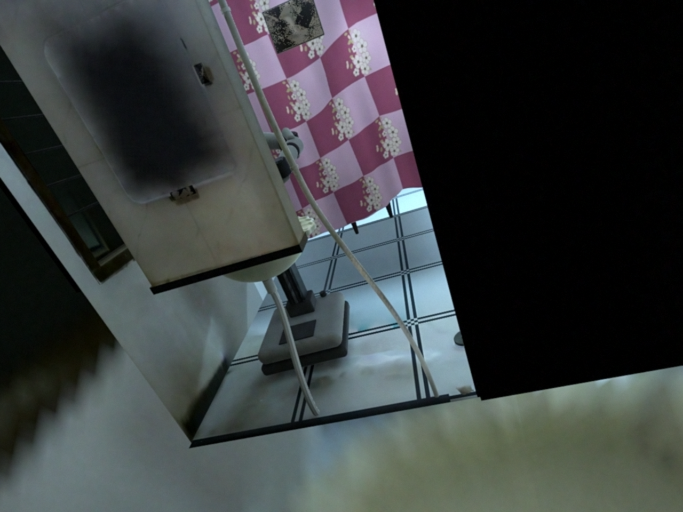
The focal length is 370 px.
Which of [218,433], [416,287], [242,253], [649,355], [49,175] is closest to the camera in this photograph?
[242,253]

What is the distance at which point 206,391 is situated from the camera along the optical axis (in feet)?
6.76

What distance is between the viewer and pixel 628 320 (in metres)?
1.29

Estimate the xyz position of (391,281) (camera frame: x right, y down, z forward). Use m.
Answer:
(0.349, 0.179, 2.591)

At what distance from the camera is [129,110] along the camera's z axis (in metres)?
1.07

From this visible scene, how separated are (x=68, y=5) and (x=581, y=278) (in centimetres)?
168.8

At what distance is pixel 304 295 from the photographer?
7.144 feet

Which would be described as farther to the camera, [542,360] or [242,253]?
[542,360]

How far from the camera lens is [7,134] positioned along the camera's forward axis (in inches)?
53.98

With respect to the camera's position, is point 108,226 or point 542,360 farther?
point 108,226

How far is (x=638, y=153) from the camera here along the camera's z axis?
1059 mm

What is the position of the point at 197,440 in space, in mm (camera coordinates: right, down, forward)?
(-712, 913, 1848)

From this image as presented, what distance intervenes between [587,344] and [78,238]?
201.4 cm

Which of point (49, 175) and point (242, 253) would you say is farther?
point (49, 175)

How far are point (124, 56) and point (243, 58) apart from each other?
31.3 centimetres

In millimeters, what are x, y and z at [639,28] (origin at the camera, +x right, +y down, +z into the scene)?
(743, -568, 934)

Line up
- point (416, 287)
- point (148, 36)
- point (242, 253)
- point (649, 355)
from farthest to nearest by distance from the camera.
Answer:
1. point (416, 287)
2. point (649, 355)
3. point (242, 253)
4. point (148, 36)

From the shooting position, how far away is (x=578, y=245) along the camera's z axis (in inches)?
46.85

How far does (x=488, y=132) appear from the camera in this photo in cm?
106.8

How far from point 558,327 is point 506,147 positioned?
2.248ft

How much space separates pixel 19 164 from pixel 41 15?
0.64 metres

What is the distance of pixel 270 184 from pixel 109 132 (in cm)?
49.3

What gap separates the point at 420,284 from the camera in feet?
8.01
